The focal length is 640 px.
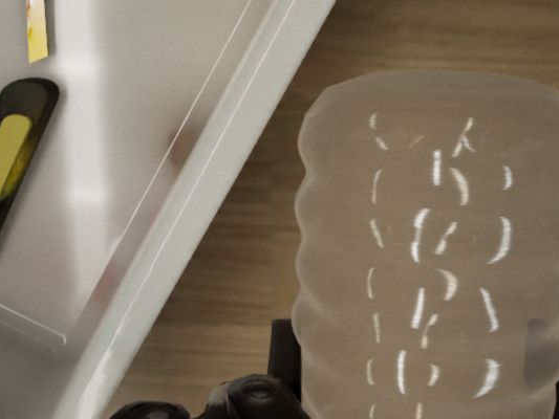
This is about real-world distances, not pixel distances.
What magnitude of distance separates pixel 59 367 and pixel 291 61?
210 millimetres

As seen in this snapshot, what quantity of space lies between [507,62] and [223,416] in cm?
22.0

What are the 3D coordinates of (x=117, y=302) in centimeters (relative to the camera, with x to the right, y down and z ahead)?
(-5.5, 3.2, 21.7)

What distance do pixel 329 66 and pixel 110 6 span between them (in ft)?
0.326

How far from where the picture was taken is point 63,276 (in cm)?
31.7

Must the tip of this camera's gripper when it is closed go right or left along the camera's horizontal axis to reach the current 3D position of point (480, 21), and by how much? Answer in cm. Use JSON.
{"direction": "right", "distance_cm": 5.3}

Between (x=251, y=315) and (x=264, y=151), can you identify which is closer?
(x=264, y=151)

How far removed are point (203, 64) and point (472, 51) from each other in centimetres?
11.8

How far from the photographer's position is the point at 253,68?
0.191 m

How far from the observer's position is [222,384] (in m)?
0.130

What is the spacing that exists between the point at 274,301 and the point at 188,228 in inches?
4.79

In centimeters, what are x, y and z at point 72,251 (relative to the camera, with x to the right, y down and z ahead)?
(-10.1, 2.1, 31.4)

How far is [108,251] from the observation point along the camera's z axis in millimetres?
313

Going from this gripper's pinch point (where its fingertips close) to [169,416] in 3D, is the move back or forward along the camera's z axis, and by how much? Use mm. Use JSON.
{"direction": "back", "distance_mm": 55}

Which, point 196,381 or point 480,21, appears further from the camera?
point 196,381

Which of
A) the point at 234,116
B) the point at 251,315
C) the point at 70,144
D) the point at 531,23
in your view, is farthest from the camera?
the point at 251,315

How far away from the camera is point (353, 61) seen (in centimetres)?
28.3

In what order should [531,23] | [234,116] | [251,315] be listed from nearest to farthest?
[234,116] → [531,23] → [251,315]

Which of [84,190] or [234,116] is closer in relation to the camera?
[234,116]

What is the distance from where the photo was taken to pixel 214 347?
0.327 m

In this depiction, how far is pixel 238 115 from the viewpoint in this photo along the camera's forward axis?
0.195 meters

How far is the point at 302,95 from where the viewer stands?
0.289m

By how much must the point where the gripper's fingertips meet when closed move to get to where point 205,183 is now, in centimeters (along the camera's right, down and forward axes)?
(-5.8, -4.3, 3.6)

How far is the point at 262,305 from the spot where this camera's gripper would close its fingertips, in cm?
16.0

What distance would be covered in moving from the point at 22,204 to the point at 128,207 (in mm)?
51

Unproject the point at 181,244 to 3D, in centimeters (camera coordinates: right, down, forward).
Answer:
(-3.2, 1.1, 20.8)

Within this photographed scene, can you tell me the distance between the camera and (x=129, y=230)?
12.15 inches
